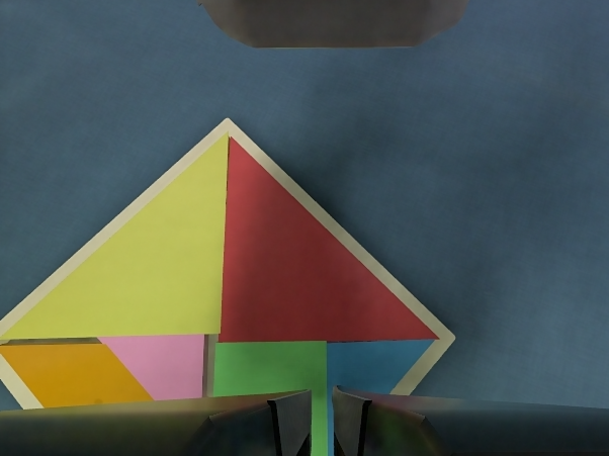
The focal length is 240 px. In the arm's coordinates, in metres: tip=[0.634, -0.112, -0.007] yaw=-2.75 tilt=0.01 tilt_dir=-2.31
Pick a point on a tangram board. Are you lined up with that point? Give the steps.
Tangram board: at (438, 327)
Spot straight below the gripper: (322, 392)
Error right in the picture ~ 0.045 m
Error up in the picture ~ 0.023 m
Picture right, in the arm's axes = (cos(yaw), sin(yaw)) = (cos(-2.75), sin(-2.75)) = (-0.924, -0.382)
Picture up, in the arm's axes = (-sin(yaw), cos(yaw)) = (0.382, -0.924)
Move = error right * picture right + error up * picture up = 0.045 * (-0.924, -0.382) + 0.023 * (0.382, -0.924) = (-0.033, -0.038) m
Target = tip + move = (0.634, -0.112) + (-0.033, -0.038) = (0.601, -0.150) m
Length of the move = sqrt((-0.033)**2 + (-0.038)**2) = 0.050 m
Lined up (within 0.02 m)? 0.050 >= 0.02, so no
